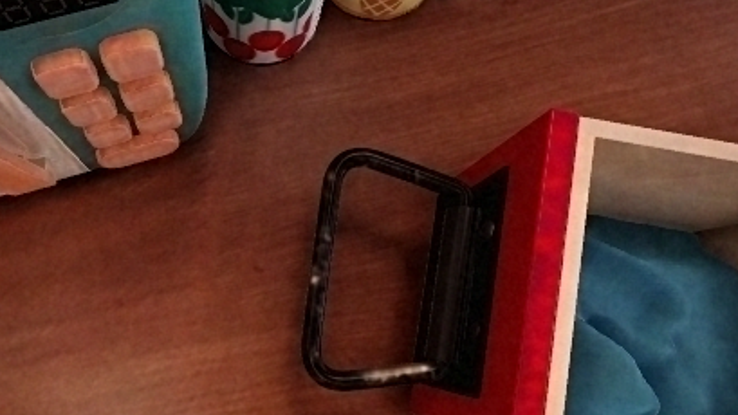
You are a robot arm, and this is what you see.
Let me know the depth of the wooden drawer at (486, 349). (in millimetres) Format: JSON
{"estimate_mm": 174}

Checking: how far is the point at (556, 83) from my camera right now in millimetres? Format: JSON
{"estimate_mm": 287}

Camera distance of the point at (152, 217) in millimetres? Format: JSON
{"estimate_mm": 214}

The point at (212, 264) — depth in millimetres? Format: JSON
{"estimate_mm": 217}

What depth would a depth sensor at the camera report for the point at (590, 150) in millimetres? Format: JSON
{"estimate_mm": 177}

